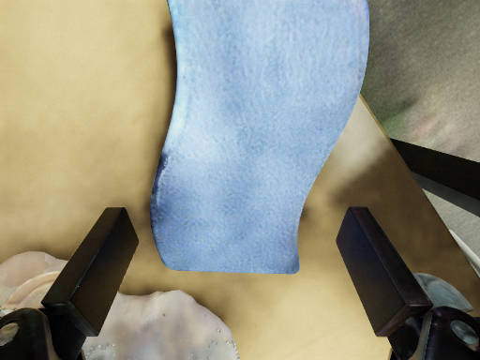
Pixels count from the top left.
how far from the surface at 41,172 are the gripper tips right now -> 9.3 cm
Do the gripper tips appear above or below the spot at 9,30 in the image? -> below
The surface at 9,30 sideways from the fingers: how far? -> 8.7 cm left
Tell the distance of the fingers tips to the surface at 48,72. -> 9.4 cm
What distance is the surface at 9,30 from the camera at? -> 8.6 cm
